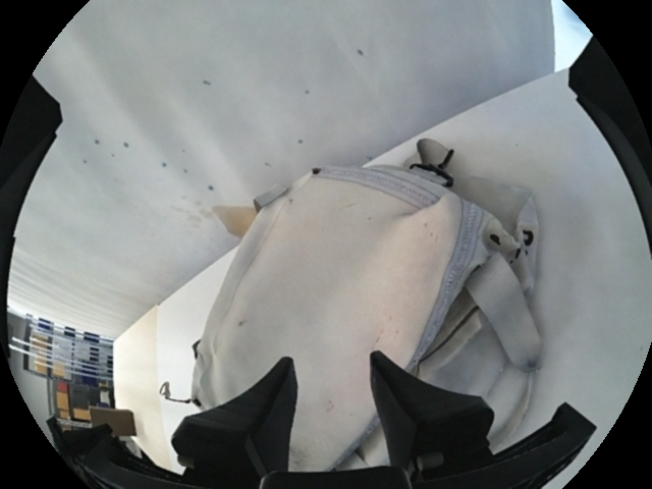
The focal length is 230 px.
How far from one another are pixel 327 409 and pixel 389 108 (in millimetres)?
413

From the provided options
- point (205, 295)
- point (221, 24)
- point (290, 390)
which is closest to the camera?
point (290, 390)

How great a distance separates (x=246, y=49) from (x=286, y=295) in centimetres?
29.9

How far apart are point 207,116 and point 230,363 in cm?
32.9

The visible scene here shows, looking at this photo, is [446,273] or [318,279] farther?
[318,279]

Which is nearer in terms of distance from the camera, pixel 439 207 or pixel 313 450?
pixel 439 207

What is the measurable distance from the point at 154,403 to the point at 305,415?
34.95 inches

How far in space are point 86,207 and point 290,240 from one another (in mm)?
510

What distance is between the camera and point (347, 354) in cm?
18.3

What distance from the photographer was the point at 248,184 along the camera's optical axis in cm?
41.6

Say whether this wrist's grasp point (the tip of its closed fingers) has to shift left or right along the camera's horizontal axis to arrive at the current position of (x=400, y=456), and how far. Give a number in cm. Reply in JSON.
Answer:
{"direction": "right", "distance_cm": 2.0}

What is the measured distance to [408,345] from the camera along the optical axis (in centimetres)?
15.5

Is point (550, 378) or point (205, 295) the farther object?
point (205, 295)

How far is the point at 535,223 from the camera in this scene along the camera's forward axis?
0.17 metres

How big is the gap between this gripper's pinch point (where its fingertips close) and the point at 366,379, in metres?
0.08

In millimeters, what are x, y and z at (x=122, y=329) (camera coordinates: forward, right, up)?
(1193, -1508, -631)

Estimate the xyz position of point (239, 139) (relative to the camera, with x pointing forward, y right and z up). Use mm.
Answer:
(327, -136, 166)

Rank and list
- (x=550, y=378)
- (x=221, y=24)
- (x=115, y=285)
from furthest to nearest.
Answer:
(x=115, y=285) > (x=221, y=24) > (x=550, y=378)

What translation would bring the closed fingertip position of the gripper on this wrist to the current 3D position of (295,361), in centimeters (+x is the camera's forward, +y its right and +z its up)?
(9.3, -3.2, -4.6)

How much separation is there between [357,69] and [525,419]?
48.4 centimetres

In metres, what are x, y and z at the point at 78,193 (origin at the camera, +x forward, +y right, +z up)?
(0.281, -0.511, 0.106)

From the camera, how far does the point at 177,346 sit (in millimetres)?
558

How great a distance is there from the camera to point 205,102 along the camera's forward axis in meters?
0.26

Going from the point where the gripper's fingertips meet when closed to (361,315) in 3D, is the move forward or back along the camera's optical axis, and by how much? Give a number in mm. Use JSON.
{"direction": "forward", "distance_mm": 74}

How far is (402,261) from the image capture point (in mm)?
165

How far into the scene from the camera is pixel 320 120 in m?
0.33

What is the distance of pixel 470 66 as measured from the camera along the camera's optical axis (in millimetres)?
256
